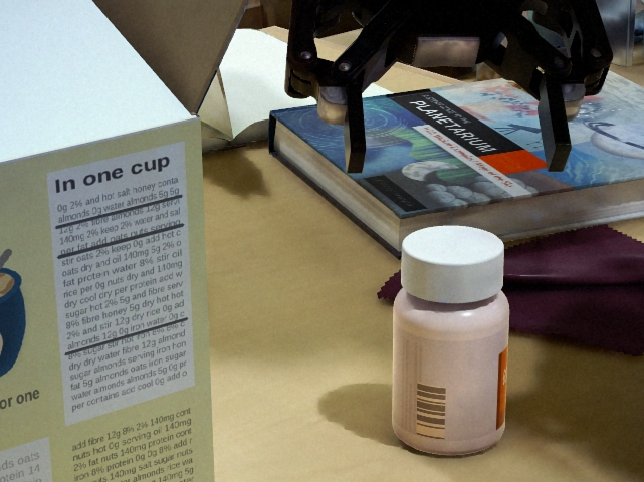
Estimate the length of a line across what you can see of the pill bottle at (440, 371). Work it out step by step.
Physical size ≈ 5.0 cm
Opposite edges: (393, 370), (507, 373)
Size in the image = √((507 − 393)² + (373 − 370)²) = 114 px
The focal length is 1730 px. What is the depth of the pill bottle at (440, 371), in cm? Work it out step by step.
Distance from the camera = focal length × physical size / size in the image = 1730 × 5.0 / 114 = 75.9 cm
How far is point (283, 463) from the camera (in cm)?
75.7
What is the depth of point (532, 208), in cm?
98.7
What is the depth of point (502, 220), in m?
0.983
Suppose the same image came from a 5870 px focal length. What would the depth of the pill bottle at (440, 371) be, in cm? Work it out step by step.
Distance from the camera = focal length × physical size / size in the image = 5870 × 5.0 / 114 = 257.5 cm
